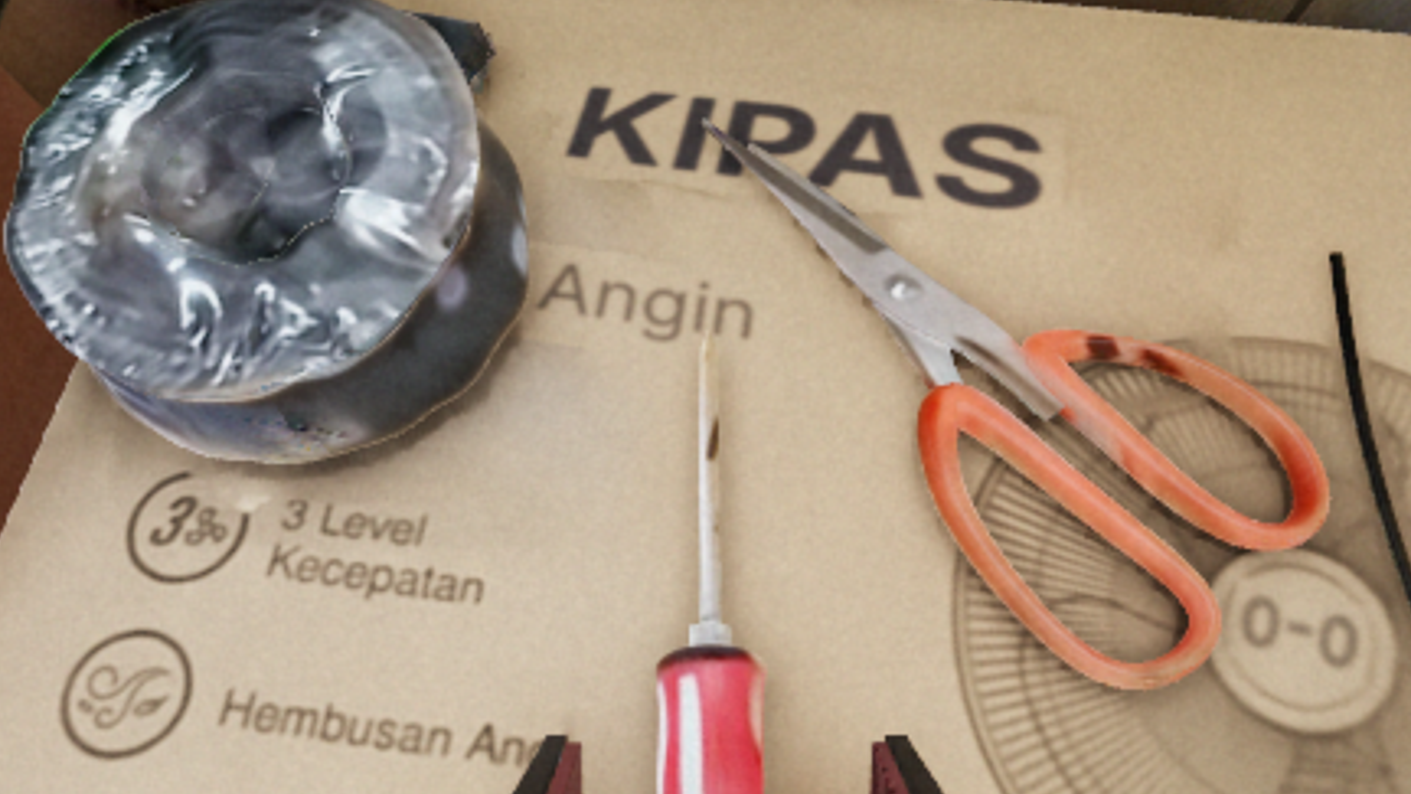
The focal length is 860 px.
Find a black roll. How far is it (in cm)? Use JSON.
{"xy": [227, 233], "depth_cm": 24.0}
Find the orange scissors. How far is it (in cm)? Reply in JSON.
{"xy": [906, 298], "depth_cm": 27.9}
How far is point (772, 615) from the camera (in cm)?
25.1
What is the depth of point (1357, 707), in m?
0.242
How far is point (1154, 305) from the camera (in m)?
0.287
